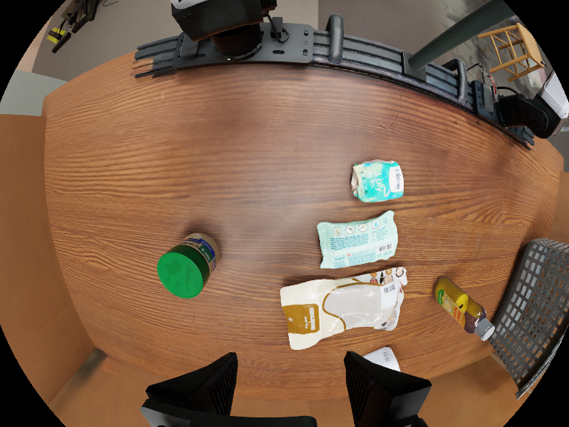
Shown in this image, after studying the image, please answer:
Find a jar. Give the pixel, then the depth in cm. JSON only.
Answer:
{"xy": [212, 249], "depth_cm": 28.3}

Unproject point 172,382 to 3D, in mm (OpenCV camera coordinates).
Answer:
(-52, 78, 65)

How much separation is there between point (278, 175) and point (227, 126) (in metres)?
0.10

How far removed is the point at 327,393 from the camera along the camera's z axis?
409mm

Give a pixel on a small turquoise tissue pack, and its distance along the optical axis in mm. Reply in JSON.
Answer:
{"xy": [373, 176], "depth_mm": 263}

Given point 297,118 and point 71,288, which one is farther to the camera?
point 71,288

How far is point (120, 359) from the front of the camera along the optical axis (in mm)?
410

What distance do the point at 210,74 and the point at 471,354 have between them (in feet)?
3.50

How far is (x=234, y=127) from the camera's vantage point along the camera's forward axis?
0.895 ft

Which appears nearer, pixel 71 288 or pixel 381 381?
pixel 381 381

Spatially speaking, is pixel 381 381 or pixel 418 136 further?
pixel 418 136

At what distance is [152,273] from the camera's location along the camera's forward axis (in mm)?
327

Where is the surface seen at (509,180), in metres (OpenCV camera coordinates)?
(0.517, -0.076, 0.280)

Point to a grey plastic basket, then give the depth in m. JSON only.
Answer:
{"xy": [501, 310], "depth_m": 0.330}

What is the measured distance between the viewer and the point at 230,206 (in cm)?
29.8

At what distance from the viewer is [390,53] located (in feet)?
0.73

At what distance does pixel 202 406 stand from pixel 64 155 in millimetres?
548

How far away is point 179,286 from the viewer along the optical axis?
0.24 m

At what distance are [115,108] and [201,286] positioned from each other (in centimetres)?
34.4

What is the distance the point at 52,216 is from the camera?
305 millimetres
